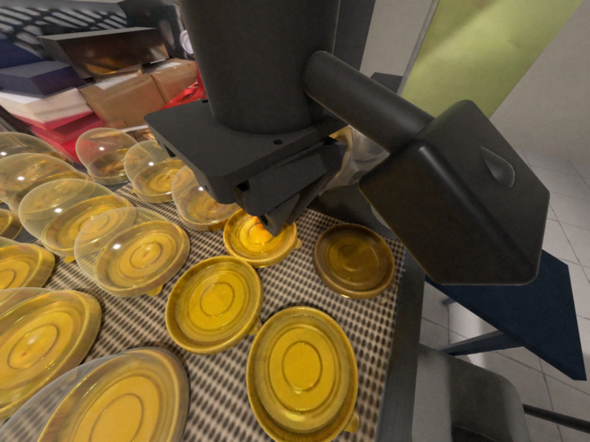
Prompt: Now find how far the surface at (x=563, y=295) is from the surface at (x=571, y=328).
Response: Around 7.8 cm

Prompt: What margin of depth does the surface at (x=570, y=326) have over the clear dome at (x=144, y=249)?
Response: Around 25.5 cm

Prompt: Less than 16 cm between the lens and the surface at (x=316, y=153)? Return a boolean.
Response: True

